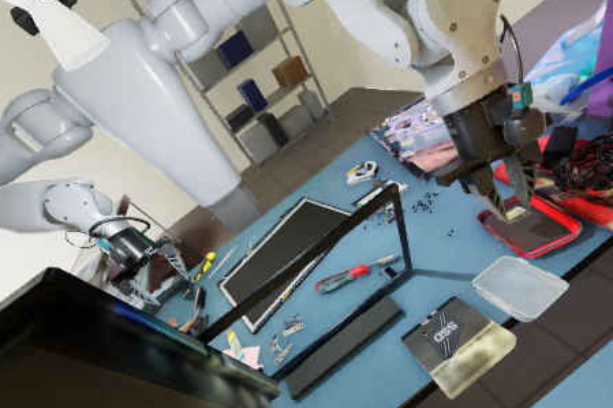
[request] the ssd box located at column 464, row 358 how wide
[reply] 3.8 in
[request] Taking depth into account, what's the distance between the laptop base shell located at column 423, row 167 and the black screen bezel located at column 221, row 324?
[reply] 20.4 in
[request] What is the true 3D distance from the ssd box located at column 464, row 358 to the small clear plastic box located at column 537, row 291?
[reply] 4.6 in
